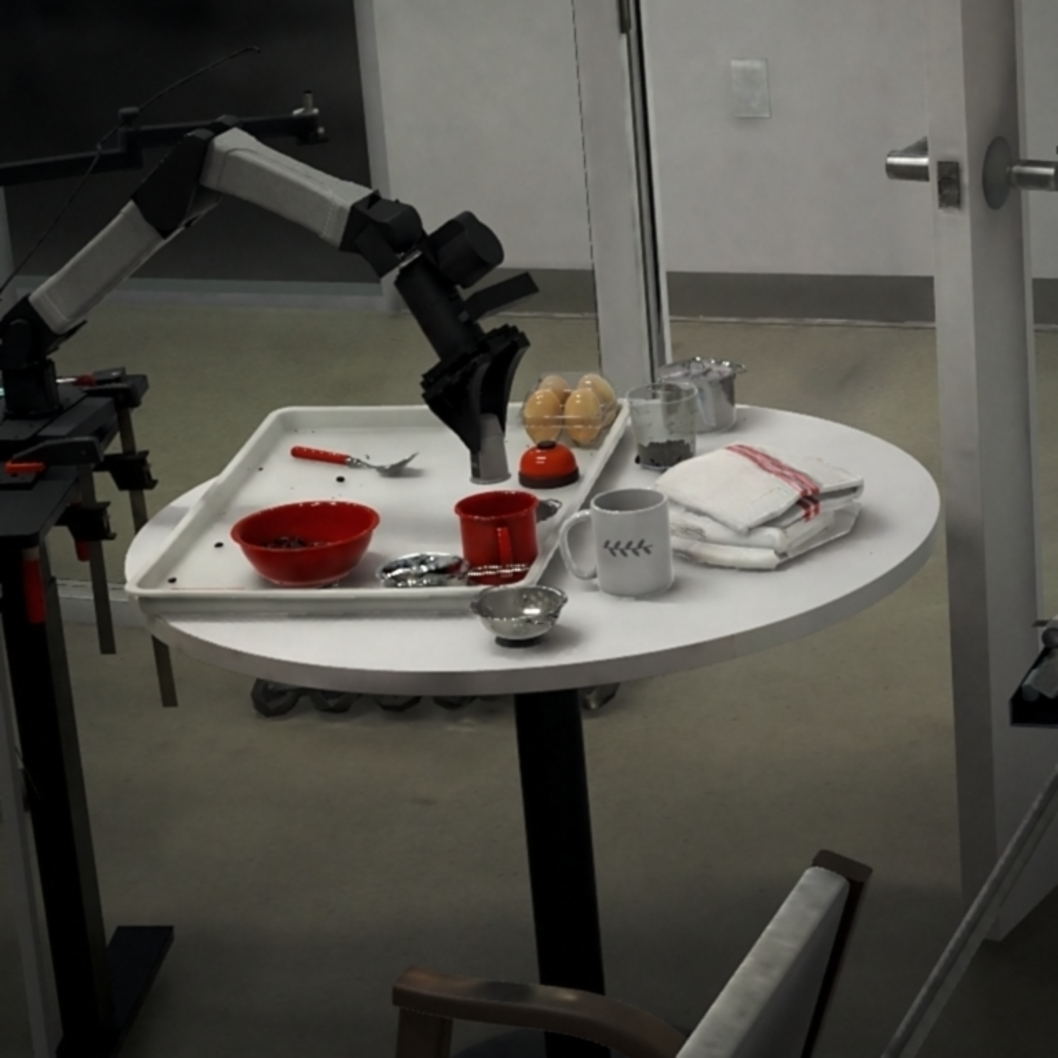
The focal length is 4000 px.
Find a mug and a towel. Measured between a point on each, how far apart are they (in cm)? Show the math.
Mug: pixel (641, 547), depth ~ 419.7 cm
Towel: pixel (750, 475), depth ~ 432.3 cm
Offset across the image ~ 14.3 cm
Depth offset = 432.3 - 419.7 = 12.6 cm
Distance = sqrt(offset across the image**2 + depth offset**2) = sqrt(14.3**2 + 12.6**2) = 19.1 cm
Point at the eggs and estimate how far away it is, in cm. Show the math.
Location: (561, 408)
Edges: (520, 409), (616, 409)
Size in pixels = 616 - 520 = 96 px
Actual size ~ 11.9 cm
Depth = focal length * actual size / size in pixels = 4000 * 11.9 / 96 = 495.8 cm
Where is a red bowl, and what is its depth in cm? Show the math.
Location: (340, 522)
Edges: (238, 544), (370, 544)
Size in pixels = 370 - 238 = 132 px
Actual size ~ 14.2 cm
Depth = focal length * actual size / size in pixels = 4000 * 14.2 / 132 = 430.3 cm
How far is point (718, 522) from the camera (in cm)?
428.5
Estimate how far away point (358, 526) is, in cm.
438.8
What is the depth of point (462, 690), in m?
4.063
